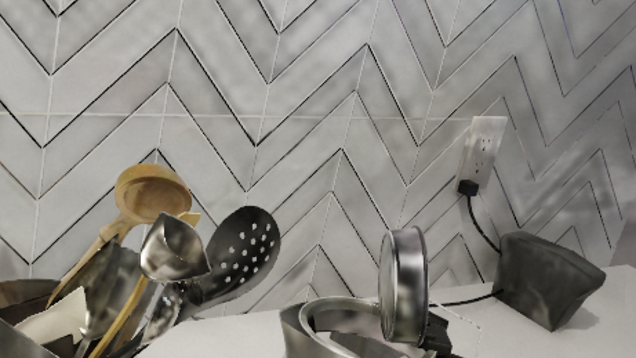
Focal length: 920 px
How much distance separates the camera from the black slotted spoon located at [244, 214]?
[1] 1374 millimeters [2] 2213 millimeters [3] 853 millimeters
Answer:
3
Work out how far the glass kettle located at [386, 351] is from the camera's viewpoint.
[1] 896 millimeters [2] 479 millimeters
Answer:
1
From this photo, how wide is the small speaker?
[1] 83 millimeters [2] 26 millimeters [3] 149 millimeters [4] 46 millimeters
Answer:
3
